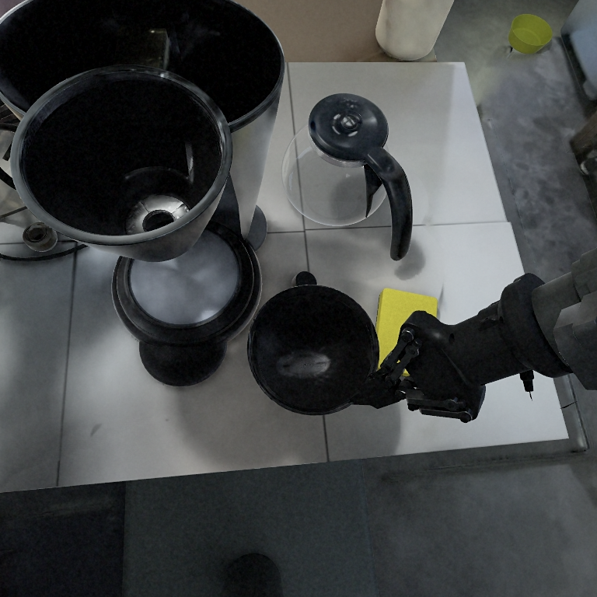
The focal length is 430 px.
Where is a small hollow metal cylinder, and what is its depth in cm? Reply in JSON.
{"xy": [37, 232], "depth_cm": 56.2}
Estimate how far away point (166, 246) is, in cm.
31.1
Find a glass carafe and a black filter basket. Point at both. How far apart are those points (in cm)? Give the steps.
Glass carafe: at (355, 163), depth ≈ 51.1 cm
Black filter basket: at (333, 350), depth ≈ 50.3 cm
Difference across the image ≈ 22.2 cm
Depth difference = 51.1 − 50.3 = 0.8 cm
Distance = √(difference across the image² + depth difference²) = √(22.2² + 0.8²) = 22.2 cm
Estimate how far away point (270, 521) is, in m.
1.003
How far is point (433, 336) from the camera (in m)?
0.330
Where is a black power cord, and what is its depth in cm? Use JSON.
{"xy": [49, 257], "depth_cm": 55.8}
